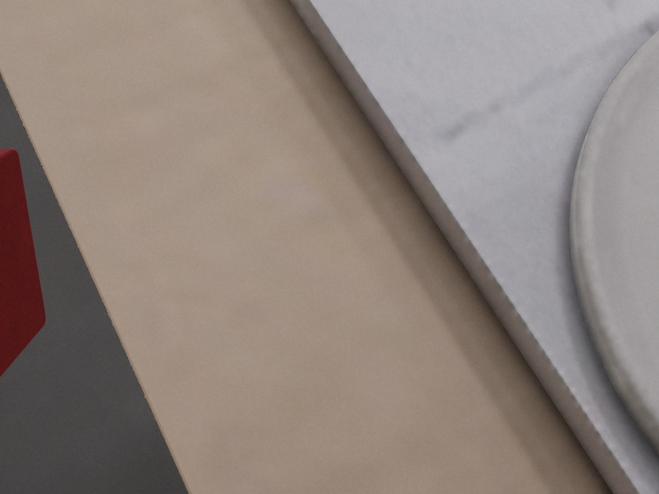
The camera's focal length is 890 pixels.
Q: Compute the distance along the gripper's forward axis from the finger tips to the spot at 601,119.
A: 167 millimetres
Q: Determine the left-right offset of the spot at 601,119 from the fingertips.
A: 62 millimetres right
Q: pointing at the spot at 133,201: required horizontal and vertical move
A: 90 millimetres left, then 61 millimetres down
Q: Would the hand remain short of the spot at 133,201 following a 100 millimetres forward move along its axis?
A: yes
Q: How much more must the gripper move forward for its fingers to be level with the spot at 332,415?
A: 124 millimetres
